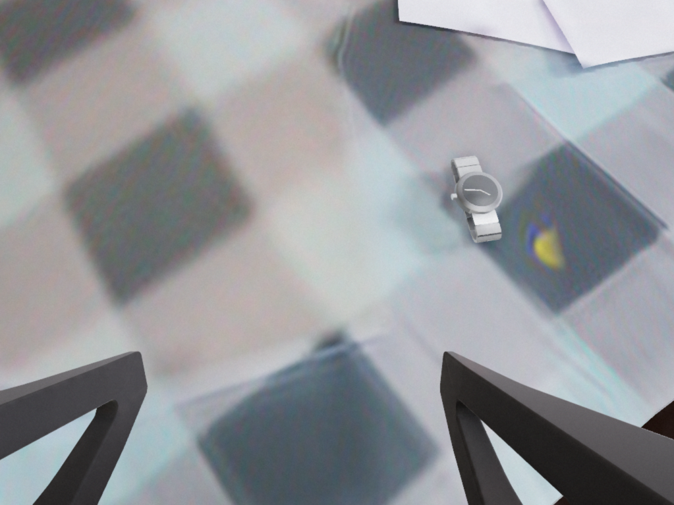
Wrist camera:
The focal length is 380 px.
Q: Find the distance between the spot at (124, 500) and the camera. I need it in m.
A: 0.215
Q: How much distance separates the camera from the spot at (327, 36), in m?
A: 0.325
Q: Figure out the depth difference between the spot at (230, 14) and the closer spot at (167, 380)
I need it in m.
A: 0.095
